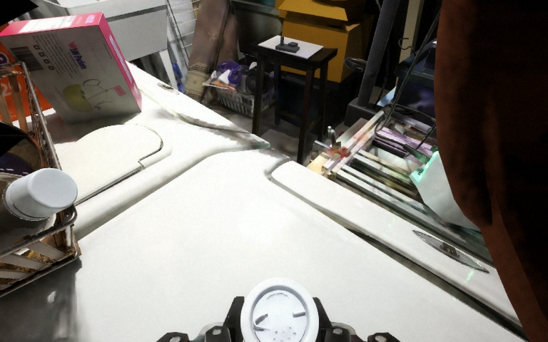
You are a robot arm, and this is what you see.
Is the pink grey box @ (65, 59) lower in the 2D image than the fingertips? no
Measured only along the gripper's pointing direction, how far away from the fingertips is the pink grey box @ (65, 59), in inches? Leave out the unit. 6.9
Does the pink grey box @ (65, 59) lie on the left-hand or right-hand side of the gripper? left
